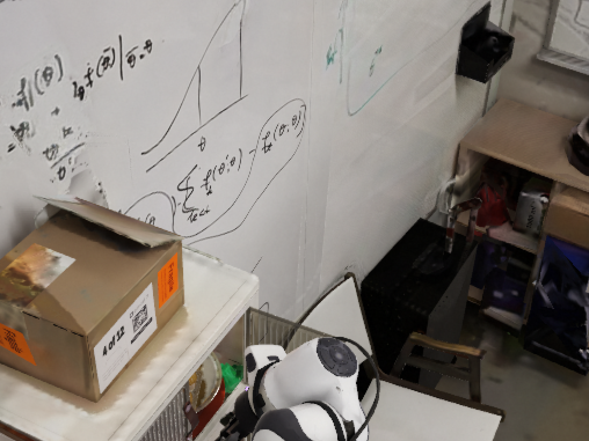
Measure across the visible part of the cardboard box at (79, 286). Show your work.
Real size: about 29.1 cm
Edge pixels: (41, 380), (112, 209)
Size in the image = sqrt((112 - 41)^2 + (380 - 209)^2) = 185 px
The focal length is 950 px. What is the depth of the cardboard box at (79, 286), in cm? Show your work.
Depth = focal length * real size / size in the image = 950 * 29.1 / 185 = 149.4 cm
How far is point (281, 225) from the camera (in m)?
2.42
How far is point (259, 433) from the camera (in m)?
1.30
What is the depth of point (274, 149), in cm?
223.0
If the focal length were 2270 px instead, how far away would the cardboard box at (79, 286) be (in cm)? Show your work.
Depth = focal length * real size / size in the image = 2270 * 29.1 / 185 = 357.1 cm
